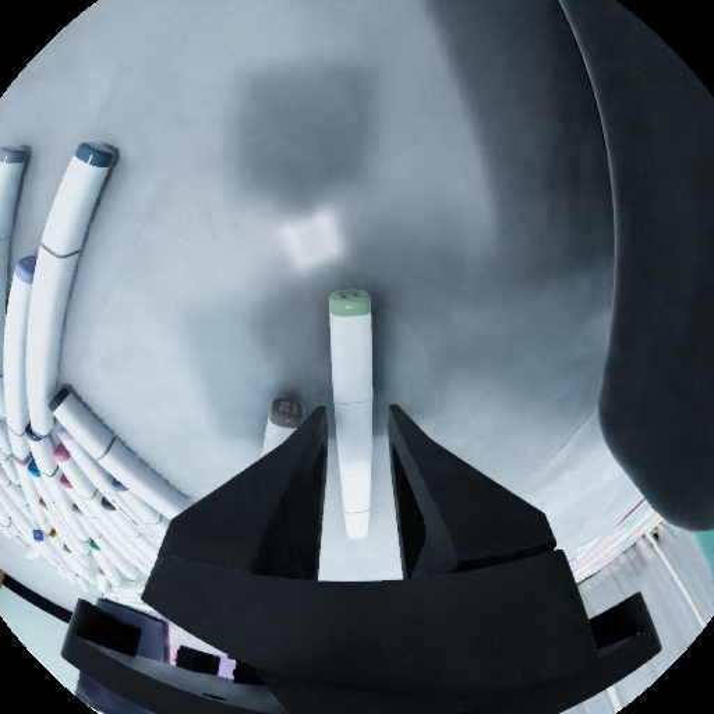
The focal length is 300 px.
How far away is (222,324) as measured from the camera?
10.2 cm

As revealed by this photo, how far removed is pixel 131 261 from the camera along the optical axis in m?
0.084

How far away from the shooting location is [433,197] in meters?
0.090

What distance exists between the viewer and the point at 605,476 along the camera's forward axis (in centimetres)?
23.6

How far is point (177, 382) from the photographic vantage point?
111 millimetres

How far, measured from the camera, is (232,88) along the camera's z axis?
62 mm

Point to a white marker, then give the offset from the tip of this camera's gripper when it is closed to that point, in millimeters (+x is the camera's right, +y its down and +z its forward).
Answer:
[346, 325], offset (-4, -33, -23)

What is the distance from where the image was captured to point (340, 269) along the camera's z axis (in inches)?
3.88

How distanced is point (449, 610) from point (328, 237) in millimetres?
99

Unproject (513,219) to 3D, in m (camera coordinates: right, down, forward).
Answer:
(0.059, -0.052, 0.096)

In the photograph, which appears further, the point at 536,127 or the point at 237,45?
the point at 536,127

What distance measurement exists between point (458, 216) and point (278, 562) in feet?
0.364

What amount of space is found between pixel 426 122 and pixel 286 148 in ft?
0.149

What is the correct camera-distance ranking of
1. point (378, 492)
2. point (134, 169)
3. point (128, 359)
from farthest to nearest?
point (378, 492) > point (128, 359) > point (134, 169)

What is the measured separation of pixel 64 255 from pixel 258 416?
0.336 feet

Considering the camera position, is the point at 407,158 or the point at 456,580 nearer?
the point at 456,580

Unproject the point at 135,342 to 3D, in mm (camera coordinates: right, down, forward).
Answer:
(-88, -6, 99)

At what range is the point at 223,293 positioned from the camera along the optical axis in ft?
0.316
